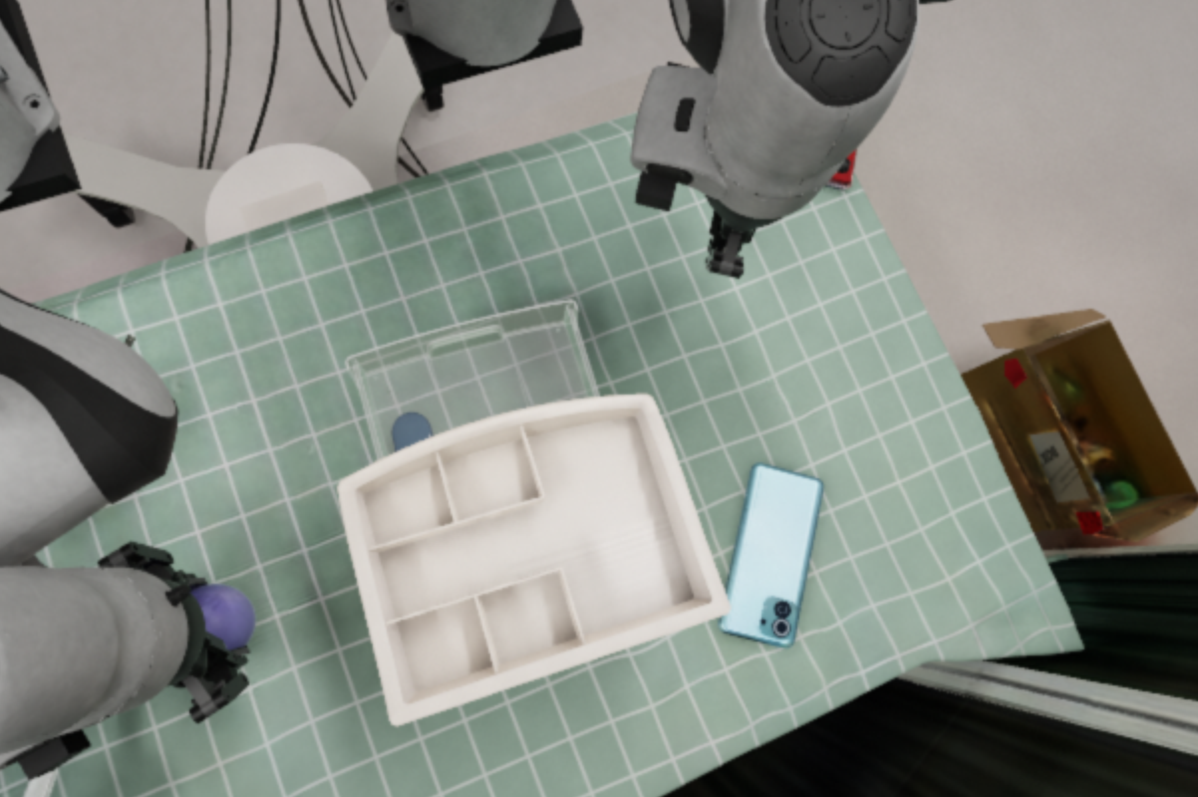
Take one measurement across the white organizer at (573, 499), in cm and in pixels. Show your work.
Physical size ≈ 21.2 cm
Edge pixels: (348, 549), (671, 441)
Size in pixels = √((671 − 348)² + (549 − 441)²) = 341 px
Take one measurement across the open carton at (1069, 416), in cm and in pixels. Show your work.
Physical size ≈ 40.9 cm
Edge pixels: (1020, 319), (1132, 541)
Size in pixels = √((1132 − 1020)² + (541 − 319)²) = 249 px
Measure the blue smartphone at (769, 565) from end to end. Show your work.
Physical size ≈ 16.3 cm
Edge pixels: (754, 641), (790, 470)
Size in pixels = √((790 − 754)² + (641 − 470)²) = 175 px
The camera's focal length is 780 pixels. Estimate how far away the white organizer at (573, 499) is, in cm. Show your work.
Depth = focal length × physical size / size in pixels = 780 × 21.2 / 341 = 48.5 cm
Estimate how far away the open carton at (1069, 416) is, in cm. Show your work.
Depth = focal length × physical size / size in pixels = 780 × 40.9 / 249 = 128.1 cm
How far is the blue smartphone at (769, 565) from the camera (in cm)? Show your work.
Depth = focal length × physical size / size in pixels = 780 × 16.3 / 175 = 72.7 cm
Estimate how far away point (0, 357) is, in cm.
33.3
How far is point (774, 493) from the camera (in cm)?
74.0
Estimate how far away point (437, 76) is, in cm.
76.8
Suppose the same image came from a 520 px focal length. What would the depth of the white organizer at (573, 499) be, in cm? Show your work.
Depth = focal length × physical size / size in pixels = 520 × 21.2 / 341 = 32.3 cm
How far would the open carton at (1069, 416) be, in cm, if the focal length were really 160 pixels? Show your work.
Depth = focal length × physical size / size in pixels = 160 × 40.9 / 249 = 26.3 cm
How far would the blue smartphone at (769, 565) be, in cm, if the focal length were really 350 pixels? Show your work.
Depth = focal length × physical size / size in pixels = 350 × 16.3 / 175 = 32.6 cm
